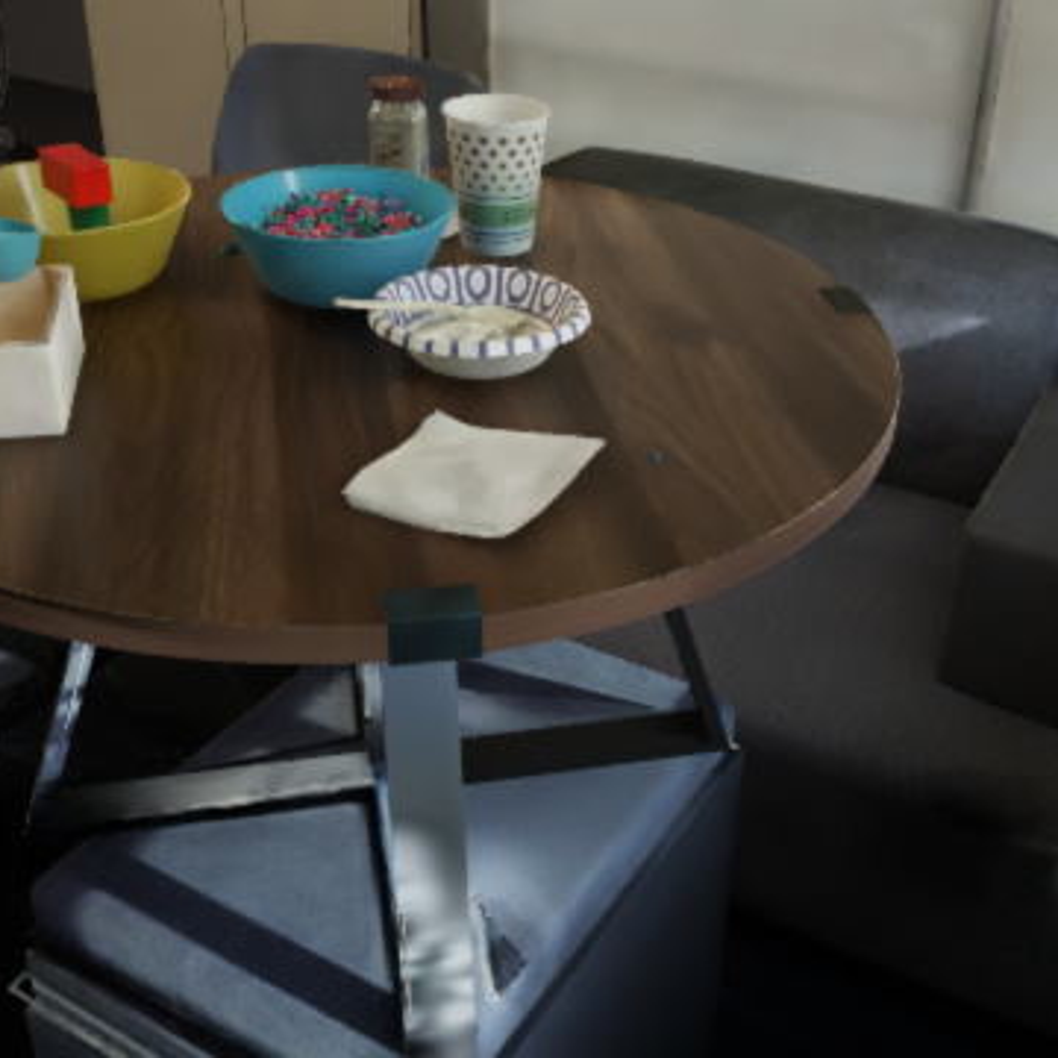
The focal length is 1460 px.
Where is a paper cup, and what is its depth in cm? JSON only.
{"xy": [504, 174], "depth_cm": 116.9}
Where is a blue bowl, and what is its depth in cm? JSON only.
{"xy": [342, 268], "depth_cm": 105.4}
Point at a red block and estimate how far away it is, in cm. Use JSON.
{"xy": [74, 186], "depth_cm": 105.7}
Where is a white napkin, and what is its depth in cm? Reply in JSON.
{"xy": [442, 462], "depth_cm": 87.6}
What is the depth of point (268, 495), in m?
0.857
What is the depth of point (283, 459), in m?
0.894
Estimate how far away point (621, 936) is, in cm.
127.6
